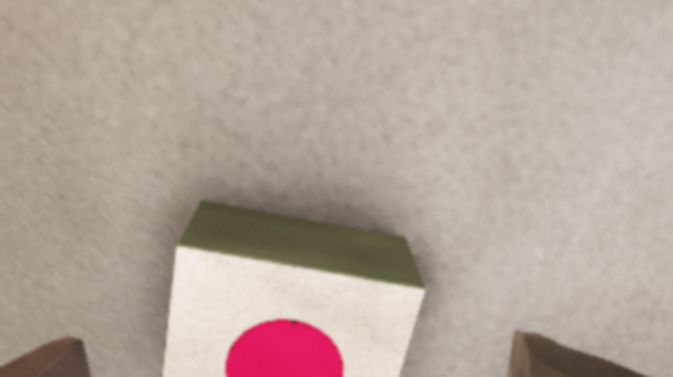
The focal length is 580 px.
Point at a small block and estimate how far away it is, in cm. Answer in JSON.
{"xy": [298, 293], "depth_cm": 8.5}
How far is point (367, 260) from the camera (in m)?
0.090
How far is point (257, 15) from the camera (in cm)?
9.0
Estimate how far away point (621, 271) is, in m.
0.107
